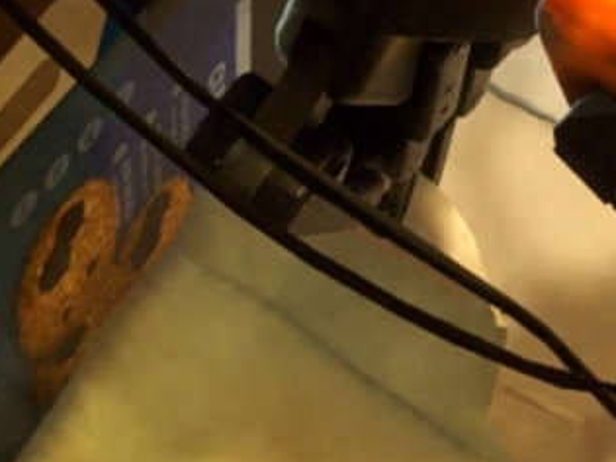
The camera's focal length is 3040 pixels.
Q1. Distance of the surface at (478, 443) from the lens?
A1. 719 millimetres.

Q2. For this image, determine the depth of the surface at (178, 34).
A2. 705 millimetres.

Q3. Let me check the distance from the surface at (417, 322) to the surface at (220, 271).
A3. 209 millimetres.

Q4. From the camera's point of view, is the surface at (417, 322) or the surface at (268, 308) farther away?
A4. The surface at (268, 308).

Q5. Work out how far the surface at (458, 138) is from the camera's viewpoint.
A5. 811 millimetres.

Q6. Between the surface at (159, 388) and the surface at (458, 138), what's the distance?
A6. 127 millimetres.

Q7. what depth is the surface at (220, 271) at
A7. 731 millimetres.

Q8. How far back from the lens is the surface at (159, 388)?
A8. 730 millimetres.

